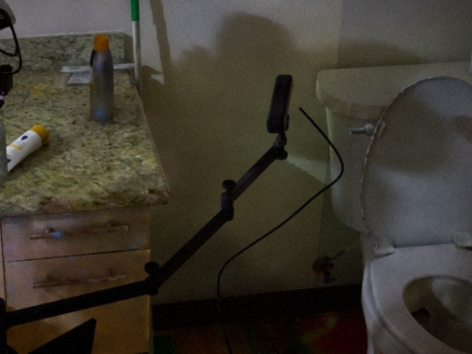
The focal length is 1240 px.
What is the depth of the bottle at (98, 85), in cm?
257.9
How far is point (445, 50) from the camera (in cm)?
312.1
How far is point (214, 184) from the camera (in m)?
3.19
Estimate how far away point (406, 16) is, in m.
3.04
